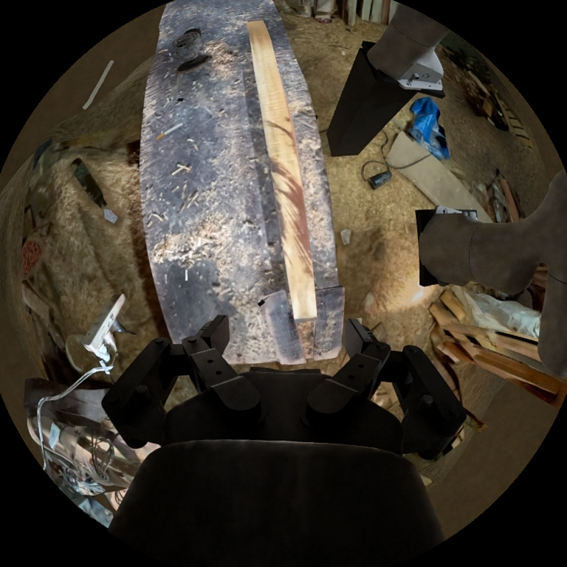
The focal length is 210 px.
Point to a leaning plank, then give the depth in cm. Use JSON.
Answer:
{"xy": [472, 353], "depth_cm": 60.3}

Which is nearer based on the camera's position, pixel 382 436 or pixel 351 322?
pixel 382 436

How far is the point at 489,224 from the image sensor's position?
213mm

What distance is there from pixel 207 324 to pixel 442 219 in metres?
0.449

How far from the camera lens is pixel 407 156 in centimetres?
82.0

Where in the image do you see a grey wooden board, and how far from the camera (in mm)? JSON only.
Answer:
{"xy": [331, 299], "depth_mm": 418}

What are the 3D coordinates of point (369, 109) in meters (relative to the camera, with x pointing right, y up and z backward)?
(0.263, 0.531, -0.445)

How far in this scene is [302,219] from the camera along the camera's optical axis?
0.321 metres

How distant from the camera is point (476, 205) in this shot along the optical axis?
31.98 inches

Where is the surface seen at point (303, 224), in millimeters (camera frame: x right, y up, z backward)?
(32, 94, -323)

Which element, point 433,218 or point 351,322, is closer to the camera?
point 351,322

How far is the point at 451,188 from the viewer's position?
0.823m

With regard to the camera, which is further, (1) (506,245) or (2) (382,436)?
(1) (506,245)

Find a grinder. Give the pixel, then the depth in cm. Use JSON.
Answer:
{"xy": [202, 60], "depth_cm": 27.2}

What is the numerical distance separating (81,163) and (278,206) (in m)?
0.857

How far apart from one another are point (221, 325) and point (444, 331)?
113.8 centimetres

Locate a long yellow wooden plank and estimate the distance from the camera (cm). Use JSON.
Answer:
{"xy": [283, 193], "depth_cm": 31.2}

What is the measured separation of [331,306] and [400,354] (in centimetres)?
32.4

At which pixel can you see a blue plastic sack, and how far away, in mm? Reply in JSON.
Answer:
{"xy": [433, 136], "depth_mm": 735}

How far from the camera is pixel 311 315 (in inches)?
14.13

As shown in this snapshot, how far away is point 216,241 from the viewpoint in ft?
1.327

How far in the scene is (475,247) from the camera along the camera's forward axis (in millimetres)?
227
